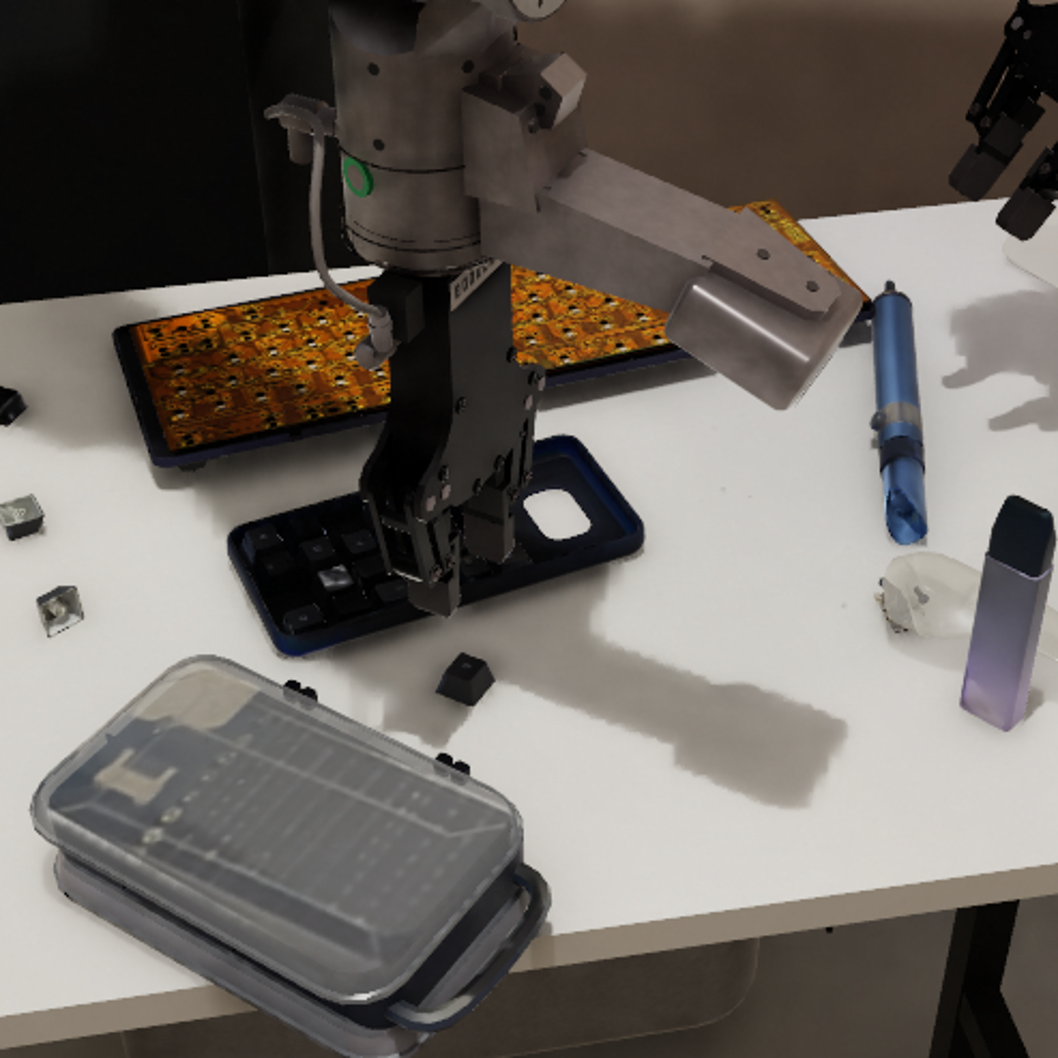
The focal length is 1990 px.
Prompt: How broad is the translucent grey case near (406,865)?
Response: about 10.5 centimetres

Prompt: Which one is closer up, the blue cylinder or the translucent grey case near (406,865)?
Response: the translucent grey case

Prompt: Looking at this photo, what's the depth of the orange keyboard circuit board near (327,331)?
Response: about 97.3 centimetres

